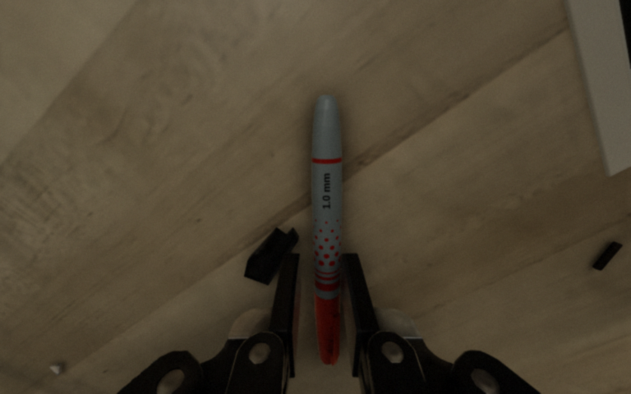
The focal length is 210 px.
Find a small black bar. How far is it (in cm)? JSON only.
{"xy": [601, 263], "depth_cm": 10.2}
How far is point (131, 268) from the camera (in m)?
0.109
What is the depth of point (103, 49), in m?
0.075
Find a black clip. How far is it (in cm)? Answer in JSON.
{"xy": [271, 249], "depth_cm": 9.8}
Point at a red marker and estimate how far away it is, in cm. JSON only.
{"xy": [323, 263], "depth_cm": 9.2}
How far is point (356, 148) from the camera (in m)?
0.087
